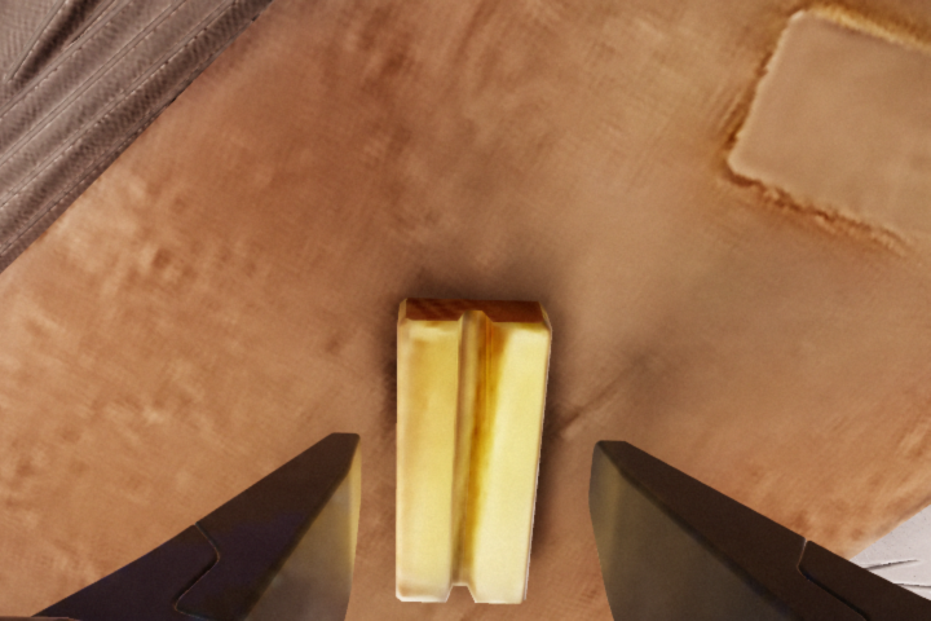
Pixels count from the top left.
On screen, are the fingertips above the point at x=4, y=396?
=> No.
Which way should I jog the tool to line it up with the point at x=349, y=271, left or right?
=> Pretty sure it's left.
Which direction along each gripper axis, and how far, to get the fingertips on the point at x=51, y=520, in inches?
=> Using the gripper's own axes, the move from the fingertips to the point at x=51, y=520 is 2.7 in left, 0.6 in down and 0.5 in forward.
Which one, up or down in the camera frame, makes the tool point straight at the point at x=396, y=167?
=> It has to go up to point at the point at x=396, y=167.
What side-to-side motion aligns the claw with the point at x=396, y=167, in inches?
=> My estimate is 0.4 in left.
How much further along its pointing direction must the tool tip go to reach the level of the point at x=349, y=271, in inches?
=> Something like 0.3 in.
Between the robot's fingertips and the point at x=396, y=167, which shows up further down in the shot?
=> In the shot, the robot's fingertips appear further down.
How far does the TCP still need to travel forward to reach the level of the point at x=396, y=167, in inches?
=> Something like 0.2 in.
